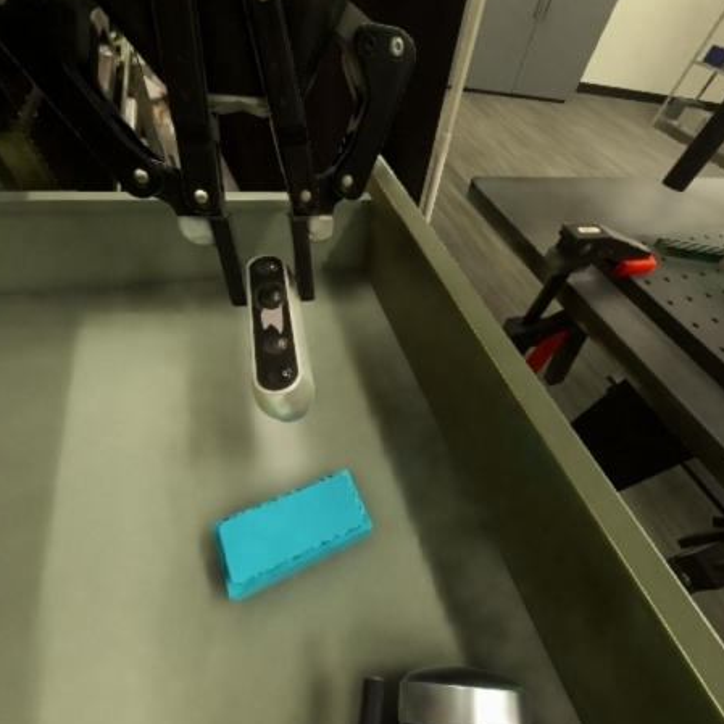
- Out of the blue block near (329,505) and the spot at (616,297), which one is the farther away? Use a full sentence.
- Given the blue block near (329,505) and the spot at (616,297), the farther one from the lens is the spot at (616,297).
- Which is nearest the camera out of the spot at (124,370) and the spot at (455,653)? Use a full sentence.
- Of the spot at (124,370) and the spot at (455,653), nearest the camera position is the spot at (455,653).
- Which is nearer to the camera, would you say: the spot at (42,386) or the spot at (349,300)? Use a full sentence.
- Of the spot at (42,386) and the spot at (349,300), the lower depth value goes to the spot at (42,386).
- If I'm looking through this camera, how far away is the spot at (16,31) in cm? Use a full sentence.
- The distance from the camera to the spot at (16,31) is 12.4 cm.
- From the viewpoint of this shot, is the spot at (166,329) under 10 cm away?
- No
